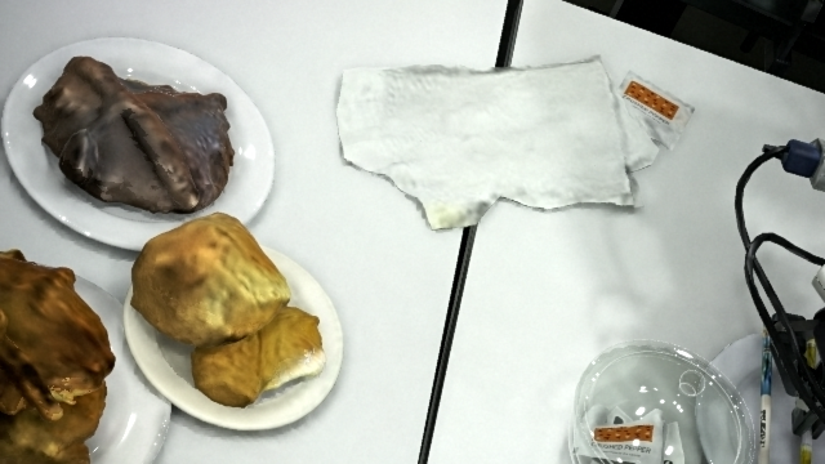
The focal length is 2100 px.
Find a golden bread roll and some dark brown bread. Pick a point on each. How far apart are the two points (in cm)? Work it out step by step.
Golden bread roll: at (235, 279), depth ≈ 132.6 cm
Dark brown bread: at (110, 119), depth ≈ 140.6 cm
Gap across the image ≈ 13.9 cm
Depth gap = 140.6 - 132.6 = 8.0 cm
Distance = √(gap across the image² + depth gap²) = √(13.9² + 8.0²) = 16.0 cm
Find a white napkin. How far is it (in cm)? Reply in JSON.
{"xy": [583, 146], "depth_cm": 157.7}
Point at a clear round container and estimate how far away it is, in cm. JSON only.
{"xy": [578, 456], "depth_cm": 136.0}
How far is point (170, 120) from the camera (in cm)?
143.0
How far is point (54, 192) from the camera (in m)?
1.401
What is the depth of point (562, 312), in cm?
147.9
